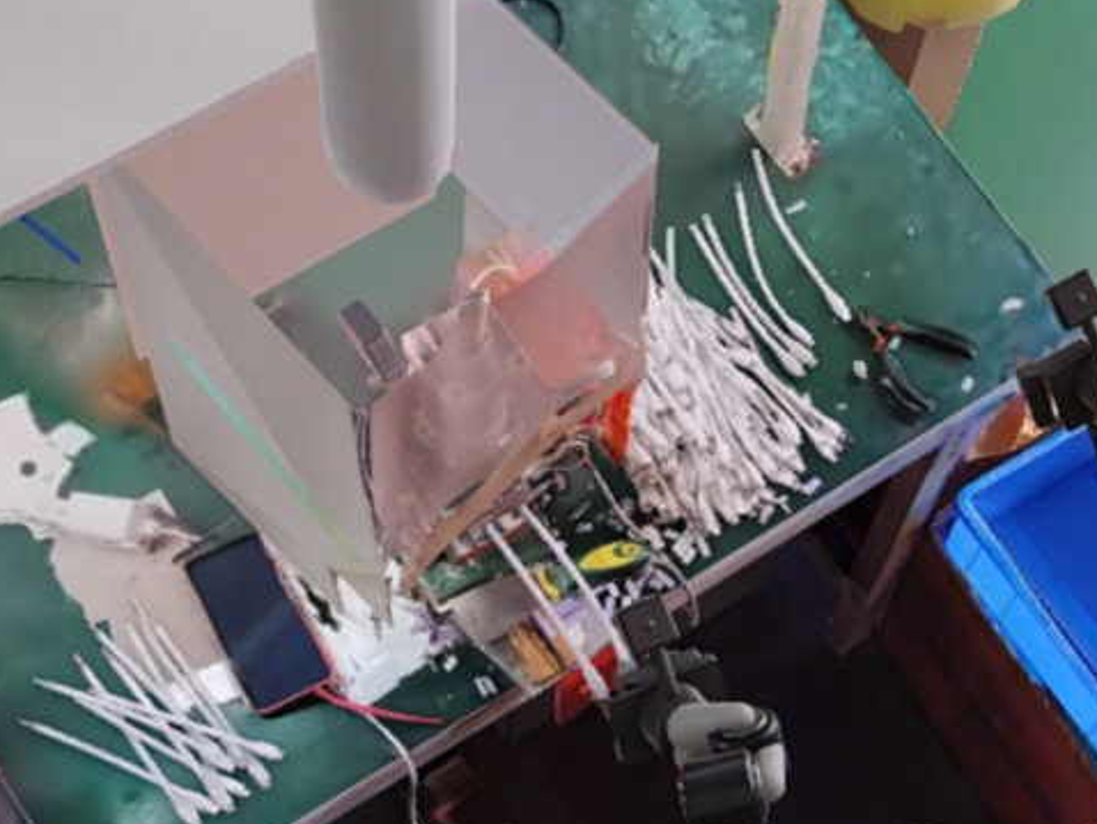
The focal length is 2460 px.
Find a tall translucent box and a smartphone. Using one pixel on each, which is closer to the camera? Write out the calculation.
Tall translucent box: pixel (446, 237), depth ≈ 172.0 cm
Smartphone: pixel (239, 616), depth ≈ 220.4 cm
Comparison: 172.0 < 220.4
Closer to the camera: tall translucent box
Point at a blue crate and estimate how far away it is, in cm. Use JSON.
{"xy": [1015, 480], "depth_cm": 268.9}
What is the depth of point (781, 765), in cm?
194.1
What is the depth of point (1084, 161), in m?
3.361
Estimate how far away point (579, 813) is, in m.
2.970
